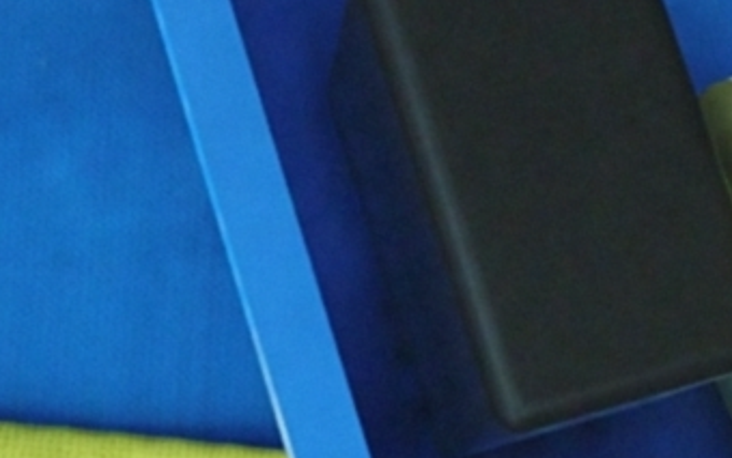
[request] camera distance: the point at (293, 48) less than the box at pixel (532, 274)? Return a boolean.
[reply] False
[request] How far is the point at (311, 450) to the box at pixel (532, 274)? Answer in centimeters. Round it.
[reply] 4 cm
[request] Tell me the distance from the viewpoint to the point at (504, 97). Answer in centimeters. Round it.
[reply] 20 cm
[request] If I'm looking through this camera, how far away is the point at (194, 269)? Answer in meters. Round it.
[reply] 0.33 m
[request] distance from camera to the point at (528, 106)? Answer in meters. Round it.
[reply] 0.20 m
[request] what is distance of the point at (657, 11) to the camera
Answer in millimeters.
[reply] 207 mm
